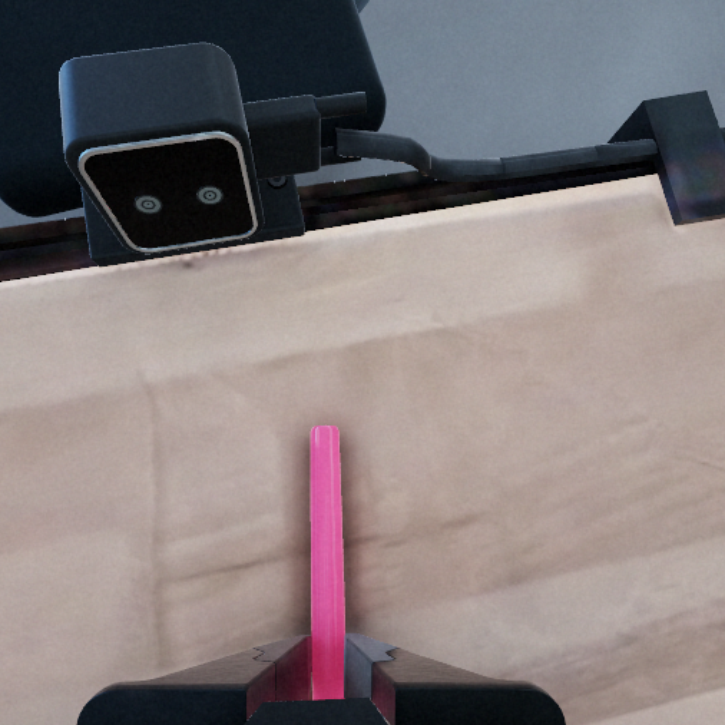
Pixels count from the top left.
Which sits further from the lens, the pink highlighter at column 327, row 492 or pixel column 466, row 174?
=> pixel column 466, row 174
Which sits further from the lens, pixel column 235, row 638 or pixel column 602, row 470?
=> pixel column 602, row 470
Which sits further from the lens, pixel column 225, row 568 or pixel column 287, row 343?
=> pixel column 287, row 343
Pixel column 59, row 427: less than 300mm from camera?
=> Yes
